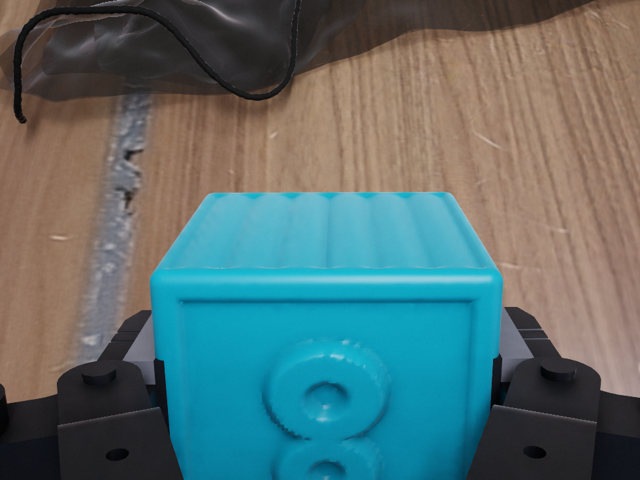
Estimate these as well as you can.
**Question:** Depth reading at the spot at (621,412)? In meters, please. Roughly is fine.
**Answer:** About 0.11 m

**Question:** Please report the distance between the lens and the spot at (137,106). In meters, please. Roughly is fine.
**Answer:** About 0.42 m

**Question:** Given the spot at (36,272) and the spot at (341,359), return the one closer to the camera.
**Answer:** The spot at (341,359)

